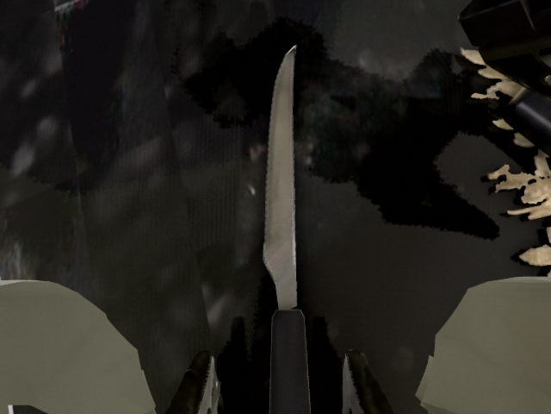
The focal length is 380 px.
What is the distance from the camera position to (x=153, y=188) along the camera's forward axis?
0.17 m

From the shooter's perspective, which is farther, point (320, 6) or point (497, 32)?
point (320, 6)

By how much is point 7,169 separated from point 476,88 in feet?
0.71

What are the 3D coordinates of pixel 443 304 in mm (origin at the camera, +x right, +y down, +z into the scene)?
(70, 40, 158)

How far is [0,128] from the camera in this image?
0.17 metres

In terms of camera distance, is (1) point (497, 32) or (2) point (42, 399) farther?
(1) point (497, 32)

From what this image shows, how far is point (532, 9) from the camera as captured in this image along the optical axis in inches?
3.50

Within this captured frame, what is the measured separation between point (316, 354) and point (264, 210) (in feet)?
0.21

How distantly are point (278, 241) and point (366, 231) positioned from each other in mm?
38

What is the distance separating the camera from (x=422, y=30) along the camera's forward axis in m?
0.18

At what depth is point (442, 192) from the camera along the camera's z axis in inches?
6.56

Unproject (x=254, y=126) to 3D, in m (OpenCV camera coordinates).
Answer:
(-0.010, -0.036, 0.173)

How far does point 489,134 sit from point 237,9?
131 millimetres

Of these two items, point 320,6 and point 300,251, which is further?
point 320,6

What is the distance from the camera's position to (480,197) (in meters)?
0.17

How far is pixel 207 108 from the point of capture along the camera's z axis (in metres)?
0.17

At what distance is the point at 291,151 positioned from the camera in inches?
6.56
